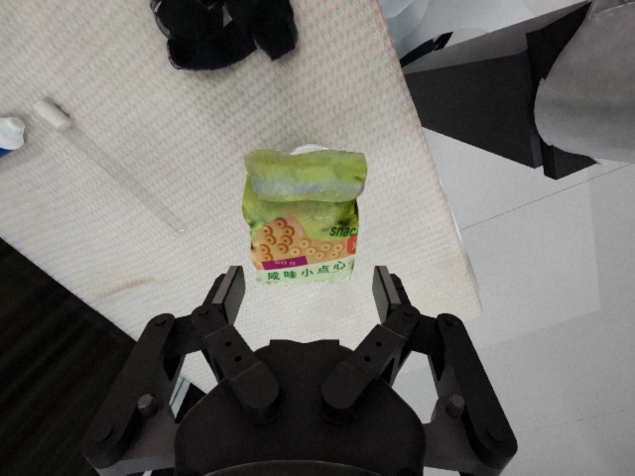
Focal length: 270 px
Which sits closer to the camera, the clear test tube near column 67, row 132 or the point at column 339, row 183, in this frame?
The point at column 339, row 183 is nearer the lens.

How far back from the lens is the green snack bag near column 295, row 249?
The depth is 21.3 cm.

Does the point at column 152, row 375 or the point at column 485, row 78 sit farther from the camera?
That's the point at column 485, row 78.

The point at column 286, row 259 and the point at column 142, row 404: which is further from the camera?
I'd go with the point at column 286, row 259.

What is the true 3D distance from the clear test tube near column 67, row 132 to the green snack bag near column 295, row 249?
I get 32.0 cm.

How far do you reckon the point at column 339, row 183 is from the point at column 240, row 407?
I'd say 13.9 cm.

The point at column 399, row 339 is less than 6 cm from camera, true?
no

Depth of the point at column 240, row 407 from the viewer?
About 9.4 cm from the camera.

